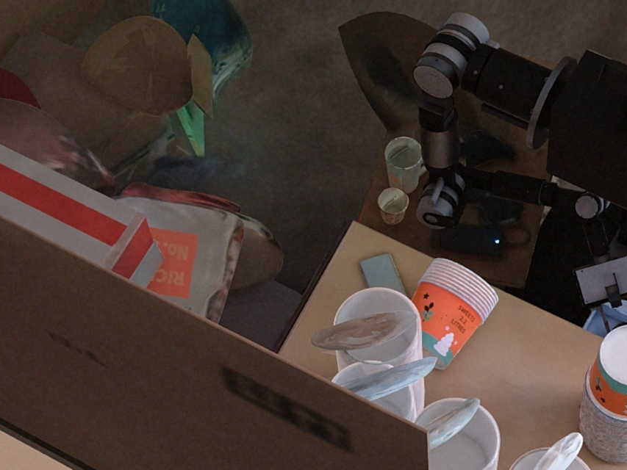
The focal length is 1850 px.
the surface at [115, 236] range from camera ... 4.02 metres
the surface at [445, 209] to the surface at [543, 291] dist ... 0.51 metres
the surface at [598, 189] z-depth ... 3.83 metres
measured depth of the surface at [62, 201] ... 4.07 metres
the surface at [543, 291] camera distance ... 4.50 metres
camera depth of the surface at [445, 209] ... 4.11 metres
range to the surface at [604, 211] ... 4.58 metres
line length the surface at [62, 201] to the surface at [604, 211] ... 1.38 metres
